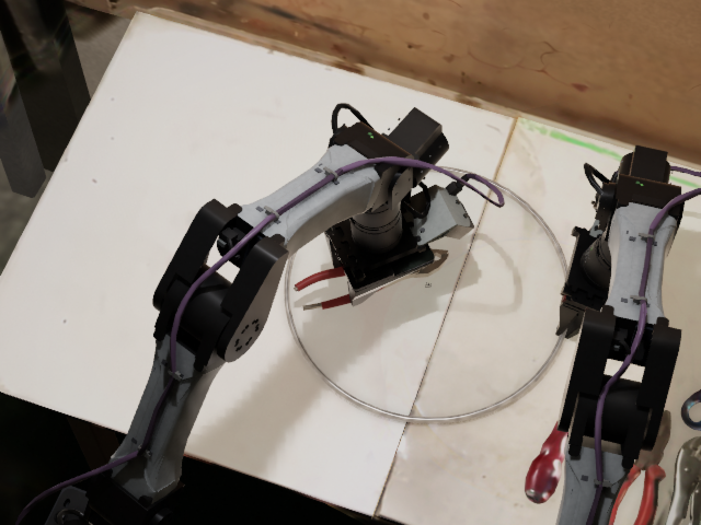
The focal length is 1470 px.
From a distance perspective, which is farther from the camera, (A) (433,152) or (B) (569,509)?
(A) (433,152)

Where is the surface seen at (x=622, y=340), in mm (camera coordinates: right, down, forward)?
(251, 72, 1352)

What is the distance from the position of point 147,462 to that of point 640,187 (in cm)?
57.5

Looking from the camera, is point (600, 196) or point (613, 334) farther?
point (600, 196)

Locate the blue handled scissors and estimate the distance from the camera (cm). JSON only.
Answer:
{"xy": [696, 397], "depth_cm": 169.7}

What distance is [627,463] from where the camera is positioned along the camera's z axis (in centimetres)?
137.2

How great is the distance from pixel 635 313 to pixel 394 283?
426 millimetres

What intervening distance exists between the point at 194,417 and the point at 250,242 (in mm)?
210

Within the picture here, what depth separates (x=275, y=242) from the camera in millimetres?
1336

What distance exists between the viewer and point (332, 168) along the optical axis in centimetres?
144.4

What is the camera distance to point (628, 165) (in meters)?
1.63

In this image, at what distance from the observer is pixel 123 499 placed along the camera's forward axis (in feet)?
4.85

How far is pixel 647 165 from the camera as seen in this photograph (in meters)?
1.60

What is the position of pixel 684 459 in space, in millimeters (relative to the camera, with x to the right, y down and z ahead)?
(378, 224, 1662)

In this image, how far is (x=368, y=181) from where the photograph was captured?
1.45m

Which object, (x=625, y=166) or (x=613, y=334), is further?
(x=625, y=166)

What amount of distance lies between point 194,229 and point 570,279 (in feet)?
1.66

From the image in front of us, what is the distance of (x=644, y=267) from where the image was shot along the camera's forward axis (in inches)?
55.65
